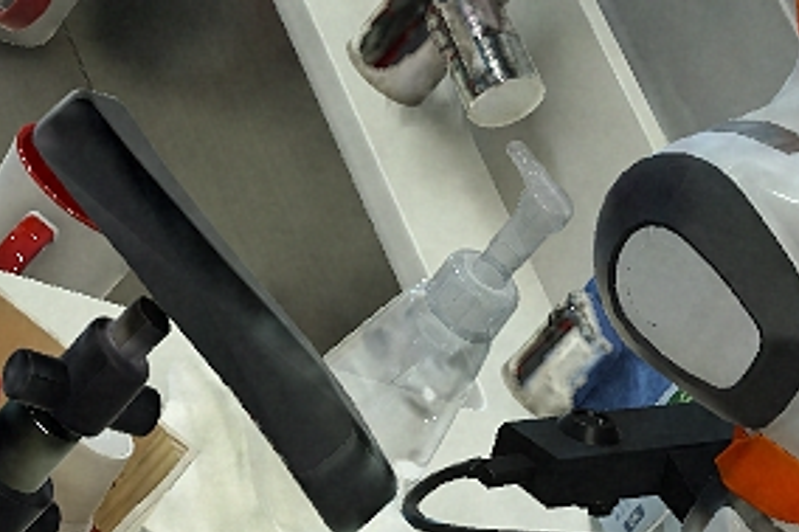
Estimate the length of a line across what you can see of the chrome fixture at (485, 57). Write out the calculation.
Actual size ≈ 4.2 cm
Edges: (450, 75), (521, 39)
Size in pixels = √((521 − 450)² + (75 − 39)²) = 80 px
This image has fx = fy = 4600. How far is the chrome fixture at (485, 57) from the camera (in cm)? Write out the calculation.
Distance = focal length × actual size ÷ size in pixels = 4600 × 4.2 ÷ 80 = 241.5 cm
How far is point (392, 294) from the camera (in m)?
2.411
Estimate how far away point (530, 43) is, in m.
2.506
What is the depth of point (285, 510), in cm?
211.5
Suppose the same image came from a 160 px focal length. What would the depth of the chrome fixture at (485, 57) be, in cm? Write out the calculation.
Distance = focal length × actual size ÷ size in pixels = 160 × 4.2 ÷ 80 = 8.4 cm
